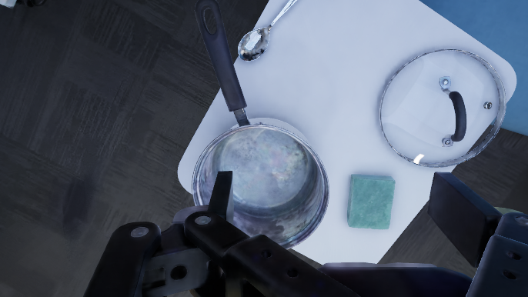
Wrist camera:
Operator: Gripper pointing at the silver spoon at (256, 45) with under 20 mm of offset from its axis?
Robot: no
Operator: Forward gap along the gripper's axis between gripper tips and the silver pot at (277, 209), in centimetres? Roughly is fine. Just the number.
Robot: 32
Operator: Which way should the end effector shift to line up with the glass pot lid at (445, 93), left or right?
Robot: right
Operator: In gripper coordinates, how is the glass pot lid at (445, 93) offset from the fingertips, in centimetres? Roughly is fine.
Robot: right 21, down 2 and forward 30
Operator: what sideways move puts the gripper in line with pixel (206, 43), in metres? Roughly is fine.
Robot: left 0.09
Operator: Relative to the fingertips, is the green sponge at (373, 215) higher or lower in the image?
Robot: lower
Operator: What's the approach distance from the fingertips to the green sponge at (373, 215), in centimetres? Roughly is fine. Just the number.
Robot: 30
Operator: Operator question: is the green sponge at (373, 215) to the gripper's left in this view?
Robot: no
